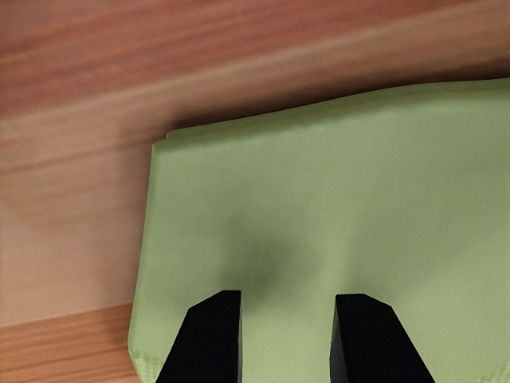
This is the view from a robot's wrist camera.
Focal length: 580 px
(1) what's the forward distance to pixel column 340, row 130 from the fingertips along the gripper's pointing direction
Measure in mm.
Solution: Still 6 millimeters.
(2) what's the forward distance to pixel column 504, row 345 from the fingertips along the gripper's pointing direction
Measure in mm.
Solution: Still 8 millimeters.
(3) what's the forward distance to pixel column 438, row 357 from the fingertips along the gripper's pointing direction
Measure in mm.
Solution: Still 8 millimeters.
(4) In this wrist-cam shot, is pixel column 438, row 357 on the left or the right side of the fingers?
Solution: Right, judging by the image.
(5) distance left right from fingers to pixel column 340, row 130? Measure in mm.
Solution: 9 millimeters to the right.
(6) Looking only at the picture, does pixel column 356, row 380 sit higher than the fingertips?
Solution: No.
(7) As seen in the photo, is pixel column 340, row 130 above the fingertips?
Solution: Yes.
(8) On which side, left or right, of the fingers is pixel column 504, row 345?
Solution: The answer is right.
